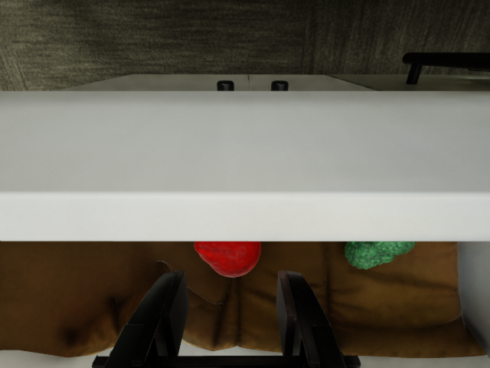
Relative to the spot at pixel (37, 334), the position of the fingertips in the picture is higher.
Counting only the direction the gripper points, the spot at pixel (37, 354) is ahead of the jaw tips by 0.9 centimeters.
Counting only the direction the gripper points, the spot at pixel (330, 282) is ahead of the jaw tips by 3.5 centimeters.
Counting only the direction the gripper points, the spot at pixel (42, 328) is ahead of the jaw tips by 1.9 centimeters.
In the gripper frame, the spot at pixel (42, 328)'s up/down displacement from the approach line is 5.2 centimeters down.
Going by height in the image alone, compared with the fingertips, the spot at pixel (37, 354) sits lower.
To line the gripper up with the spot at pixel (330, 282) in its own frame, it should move 6.6 centimeters right and 2.7 centimeters down.
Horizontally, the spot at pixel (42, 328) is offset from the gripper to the left.
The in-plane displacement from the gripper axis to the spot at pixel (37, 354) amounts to 13.0 centimeters left and 6.3 centimeters down.
